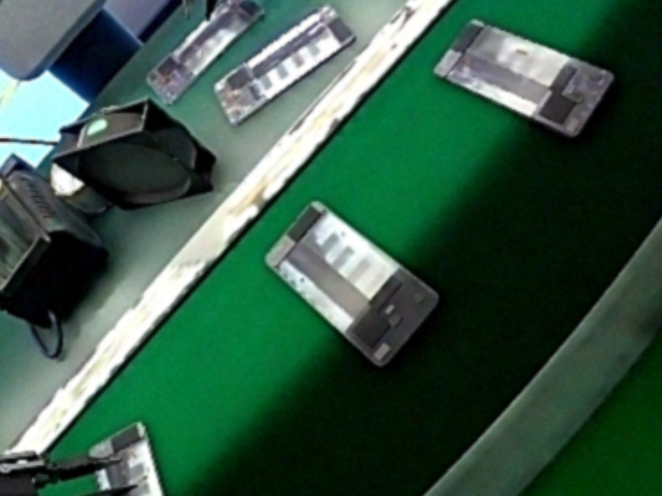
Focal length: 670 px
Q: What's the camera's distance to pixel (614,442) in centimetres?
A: 43.2 cm.
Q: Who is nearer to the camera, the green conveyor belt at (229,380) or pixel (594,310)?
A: Pixel (594,310).
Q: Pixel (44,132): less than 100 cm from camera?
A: No.
